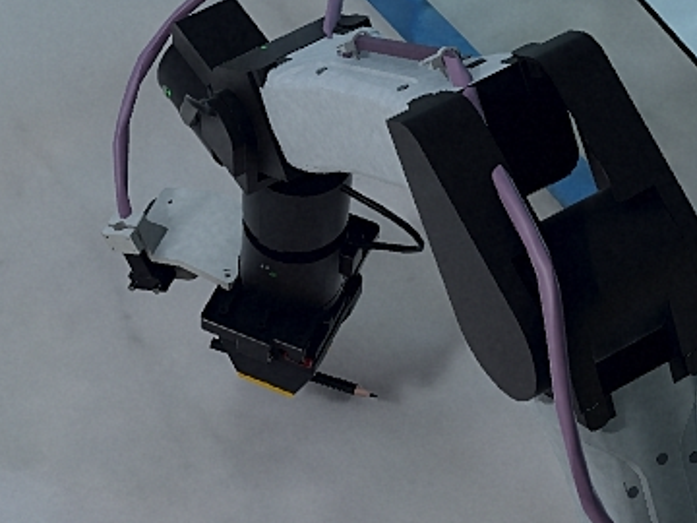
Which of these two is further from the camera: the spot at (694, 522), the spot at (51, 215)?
the spot at (51, 215)
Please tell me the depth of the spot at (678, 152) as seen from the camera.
~1.5 m
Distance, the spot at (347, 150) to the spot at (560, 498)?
~0.3 m
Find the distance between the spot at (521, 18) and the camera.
~1.6 m
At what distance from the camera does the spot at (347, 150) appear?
~1.1 m
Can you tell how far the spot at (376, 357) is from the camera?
~1.4 m
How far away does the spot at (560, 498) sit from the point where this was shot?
~1.3 m
